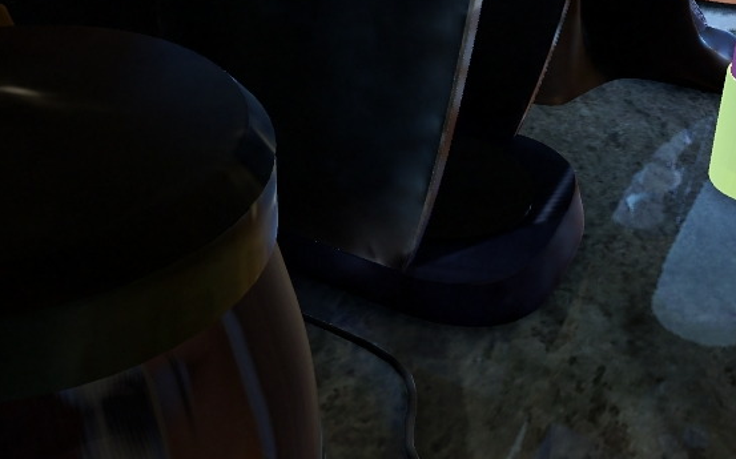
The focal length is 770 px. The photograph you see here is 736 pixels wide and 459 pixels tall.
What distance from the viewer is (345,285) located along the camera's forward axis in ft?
1.419

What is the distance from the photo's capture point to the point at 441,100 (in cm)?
34.2

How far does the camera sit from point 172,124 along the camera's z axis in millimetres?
195

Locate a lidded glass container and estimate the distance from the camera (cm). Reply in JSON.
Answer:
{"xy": [12, 132], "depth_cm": 18.5}

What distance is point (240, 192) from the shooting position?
183 mm

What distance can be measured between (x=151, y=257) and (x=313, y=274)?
0.279 meters

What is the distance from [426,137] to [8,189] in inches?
8.58

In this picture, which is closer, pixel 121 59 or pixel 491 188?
pixel 121 59

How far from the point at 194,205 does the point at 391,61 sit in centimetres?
19.3

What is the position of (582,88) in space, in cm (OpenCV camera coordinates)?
(19.1, -12.6, 67.7)

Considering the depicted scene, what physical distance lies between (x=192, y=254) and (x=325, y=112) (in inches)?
8.60

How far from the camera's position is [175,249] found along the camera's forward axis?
0.167 m

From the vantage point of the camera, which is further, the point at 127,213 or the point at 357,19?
the point at 357,19

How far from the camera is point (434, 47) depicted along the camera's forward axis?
0.332m

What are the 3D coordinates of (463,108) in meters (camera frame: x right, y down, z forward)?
(0.068, -0.086, 0.541)

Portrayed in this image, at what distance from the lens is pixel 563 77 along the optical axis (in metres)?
0.656

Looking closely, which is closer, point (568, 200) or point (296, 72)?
point (296, 72)

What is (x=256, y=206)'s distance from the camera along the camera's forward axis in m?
0.189
